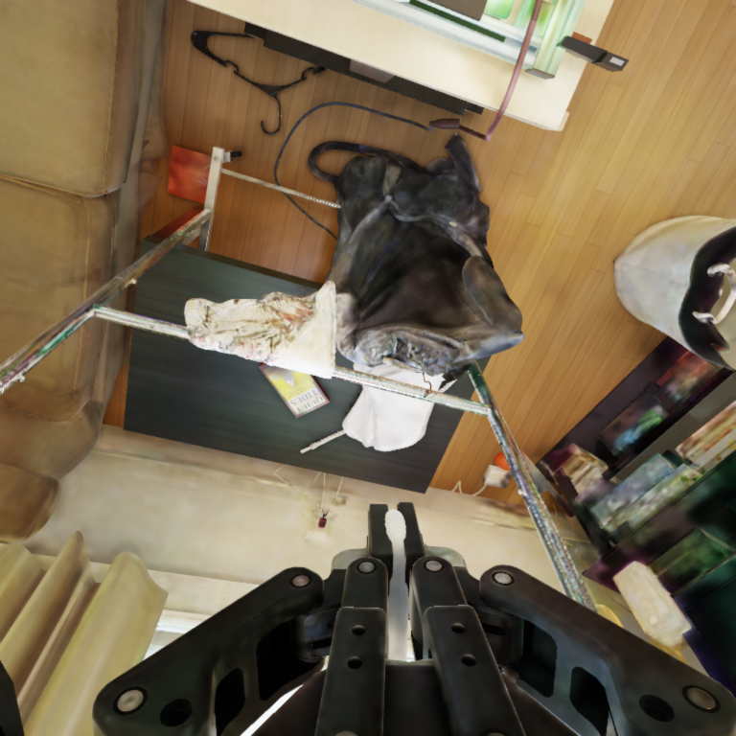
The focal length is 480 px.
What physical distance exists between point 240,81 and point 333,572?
1.527 m

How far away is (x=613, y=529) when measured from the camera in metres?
1.684

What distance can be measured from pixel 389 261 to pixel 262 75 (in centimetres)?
64.8

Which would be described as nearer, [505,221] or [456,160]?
[456,160]

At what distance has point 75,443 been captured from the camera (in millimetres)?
1381

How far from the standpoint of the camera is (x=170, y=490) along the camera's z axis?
172.1 centimetres

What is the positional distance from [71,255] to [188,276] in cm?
26.0

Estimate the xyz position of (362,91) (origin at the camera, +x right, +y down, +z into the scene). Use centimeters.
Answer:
(-1.5, -78.7, 137.9)

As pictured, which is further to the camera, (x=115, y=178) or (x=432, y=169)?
(x=432, y=169)

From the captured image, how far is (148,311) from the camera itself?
1191 mm

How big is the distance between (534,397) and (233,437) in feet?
3.804

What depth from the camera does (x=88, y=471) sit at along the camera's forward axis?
1690 millimetres

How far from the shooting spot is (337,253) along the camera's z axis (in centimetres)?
122.0

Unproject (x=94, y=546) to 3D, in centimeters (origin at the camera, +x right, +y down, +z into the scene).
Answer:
(-82.1, 53.7, 145.4)

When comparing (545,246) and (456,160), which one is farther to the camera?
(545,246)

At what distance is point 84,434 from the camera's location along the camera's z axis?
1424mm

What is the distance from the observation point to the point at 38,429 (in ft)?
4.335
